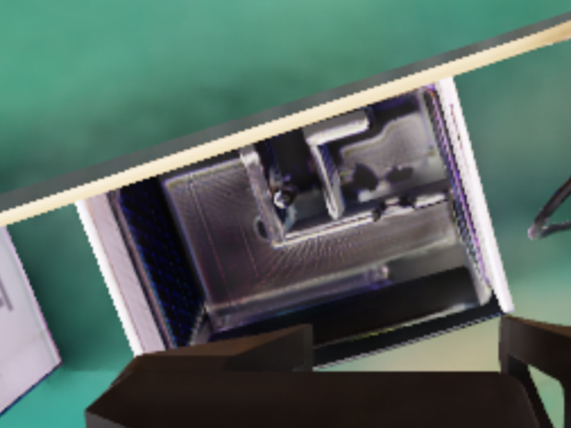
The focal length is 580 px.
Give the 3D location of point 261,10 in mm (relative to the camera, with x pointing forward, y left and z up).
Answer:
(302, 10, 105)

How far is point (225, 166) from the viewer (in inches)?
12.60

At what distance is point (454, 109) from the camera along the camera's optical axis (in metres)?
0.237

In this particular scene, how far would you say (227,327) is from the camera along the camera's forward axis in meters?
0.341

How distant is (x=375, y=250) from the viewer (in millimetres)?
315

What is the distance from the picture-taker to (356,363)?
0.336 m

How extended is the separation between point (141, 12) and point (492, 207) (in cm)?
20.9

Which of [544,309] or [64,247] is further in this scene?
[64,247]

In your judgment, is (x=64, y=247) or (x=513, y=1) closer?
(x=513, y=1)

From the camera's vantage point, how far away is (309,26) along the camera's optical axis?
0.299 m

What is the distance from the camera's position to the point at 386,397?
3.71 inches

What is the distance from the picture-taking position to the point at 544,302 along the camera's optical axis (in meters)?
0.307

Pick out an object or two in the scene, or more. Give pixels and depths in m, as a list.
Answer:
- open box [141, 336]: 0.291 m

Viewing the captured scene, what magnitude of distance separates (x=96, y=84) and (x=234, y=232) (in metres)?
0.105

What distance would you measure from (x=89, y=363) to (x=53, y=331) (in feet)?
0.088

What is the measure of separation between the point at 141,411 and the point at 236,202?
227 mm

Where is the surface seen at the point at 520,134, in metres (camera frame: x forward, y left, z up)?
(0.289, -0.124, 0.042)
